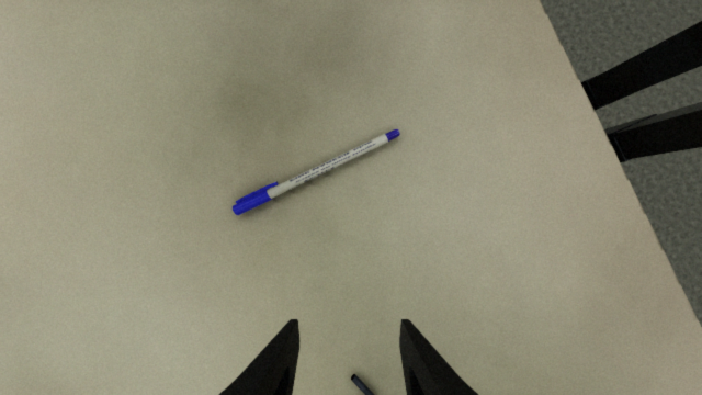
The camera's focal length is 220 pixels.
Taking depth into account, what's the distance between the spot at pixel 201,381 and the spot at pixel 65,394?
12.3 cm.
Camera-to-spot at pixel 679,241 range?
92.7 cm.
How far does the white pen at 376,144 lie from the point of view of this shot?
19.4 cm.
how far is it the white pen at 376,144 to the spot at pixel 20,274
35.0 cm.
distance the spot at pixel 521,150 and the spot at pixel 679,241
146.4 cm.
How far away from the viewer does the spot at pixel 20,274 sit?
20.0 cm.
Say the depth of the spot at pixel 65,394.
19.5 cm.
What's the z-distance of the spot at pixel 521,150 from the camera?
20.2 cm.
